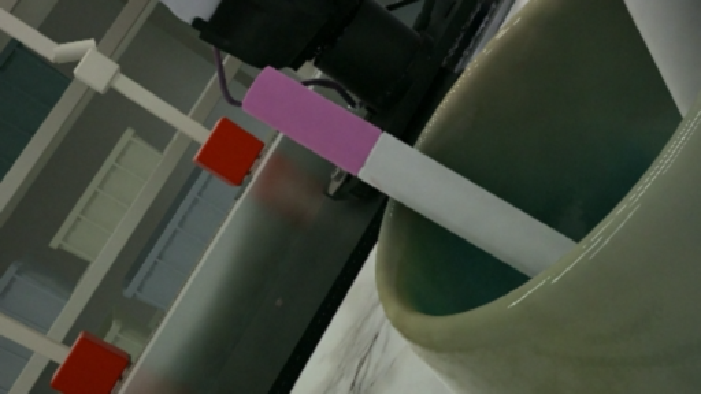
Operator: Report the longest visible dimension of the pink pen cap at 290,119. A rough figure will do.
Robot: About 3 cm.
